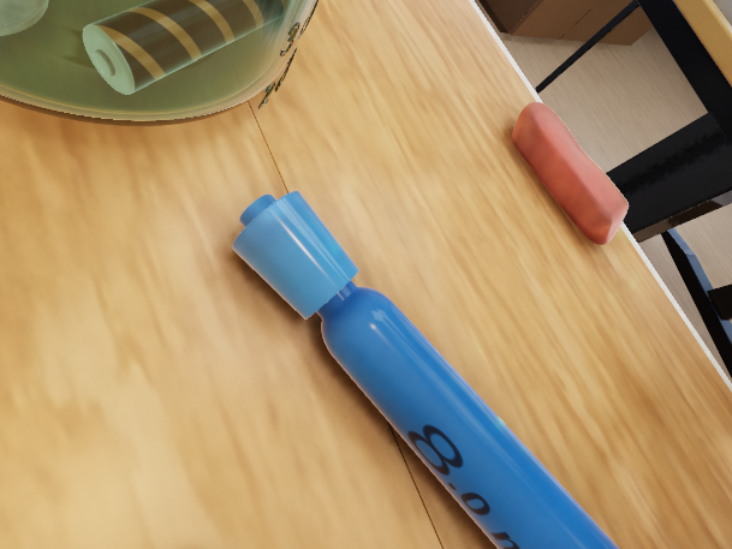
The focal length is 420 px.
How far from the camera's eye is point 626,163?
59.0 centimetres

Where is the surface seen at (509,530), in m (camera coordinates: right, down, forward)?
(0.025, 0.046, 0.085)

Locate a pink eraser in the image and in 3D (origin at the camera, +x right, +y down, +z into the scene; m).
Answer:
(591, 213), at (0.078, -0.023, 0.153)

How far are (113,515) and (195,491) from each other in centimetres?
1.2

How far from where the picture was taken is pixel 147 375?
0.249 feet

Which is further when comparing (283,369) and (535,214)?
(535,214)

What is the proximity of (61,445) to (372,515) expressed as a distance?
2.23 inches

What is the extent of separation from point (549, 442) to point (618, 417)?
0.031 m

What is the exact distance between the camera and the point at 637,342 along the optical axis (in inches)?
5.99

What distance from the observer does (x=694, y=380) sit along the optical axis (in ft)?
0.524

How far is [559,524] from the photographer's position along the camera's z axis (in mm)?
86

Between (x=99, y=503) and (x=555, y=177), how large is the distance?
15.8 centimetres

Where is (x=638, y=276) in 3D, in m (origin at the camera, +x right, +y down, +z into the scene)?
(0.101, -0.001, 0.169)

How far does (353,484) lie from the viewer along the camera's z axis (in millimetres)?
88

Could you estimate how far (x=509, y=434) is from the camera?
89mm

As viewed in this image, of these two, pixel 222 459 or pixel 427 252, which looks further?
pixel 427 252

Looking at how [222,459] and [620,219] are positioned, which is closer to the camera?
[222,459]

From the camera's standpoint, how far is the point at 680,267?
4.992ft
